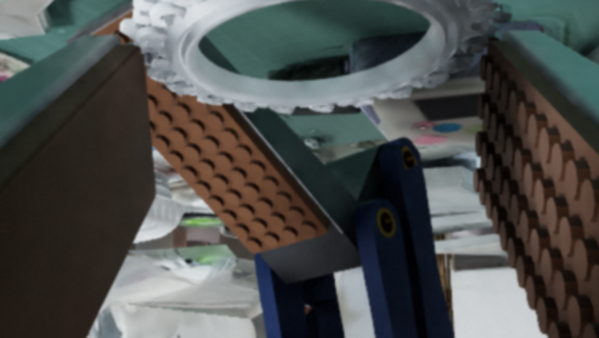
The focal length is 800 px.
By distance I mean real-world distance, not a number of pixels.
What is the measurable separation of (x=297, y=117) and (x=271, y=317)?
103 mm

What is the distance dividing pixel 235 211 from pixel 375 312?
3.2cm

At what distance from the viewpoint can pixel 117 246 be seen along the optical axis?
0.084 m

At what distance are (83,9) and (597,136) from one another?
0.141 metres

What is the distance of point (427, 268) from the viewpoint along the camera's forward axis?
0.524 ft

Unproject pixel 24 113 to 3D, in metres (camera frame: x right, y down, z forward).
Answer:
(-0.023, -0.005, 0.067)

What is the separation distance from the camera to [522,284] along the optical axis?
7.6 cm

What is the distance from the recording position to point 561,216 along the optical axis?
0.212ft

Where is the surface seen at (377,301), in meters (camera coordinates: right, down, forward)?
(0.015, 0.025, 0.148)

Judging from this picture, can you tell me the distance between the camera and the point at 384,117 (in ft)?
0.675

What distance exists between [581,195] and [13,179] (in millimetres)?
41

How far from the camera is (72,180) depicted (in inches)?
2.73

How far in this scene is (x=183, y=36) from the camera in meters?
0.091

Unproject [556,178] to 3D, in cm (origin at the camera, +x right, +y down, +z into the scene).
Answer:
(2.1, 0.1, 6.5)

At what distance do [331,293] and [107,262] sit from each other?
10.4 cm

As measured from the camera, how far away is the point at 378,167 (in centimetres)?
16.5

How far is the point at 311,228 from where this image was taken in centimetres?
14.7
